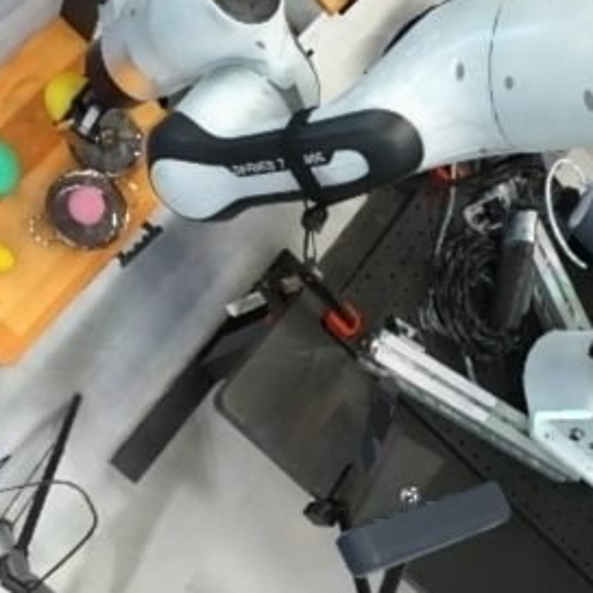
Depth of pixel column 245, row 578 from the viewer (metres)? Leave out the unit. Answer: 1.545
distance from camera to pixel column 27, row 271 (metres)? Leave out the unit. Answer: 0.920
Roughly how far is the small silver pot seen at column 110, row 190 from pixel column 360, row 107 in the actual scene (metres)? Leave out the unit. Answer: 0.500
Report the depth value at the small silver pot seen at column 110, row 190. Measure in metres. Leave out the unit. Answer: 0.972
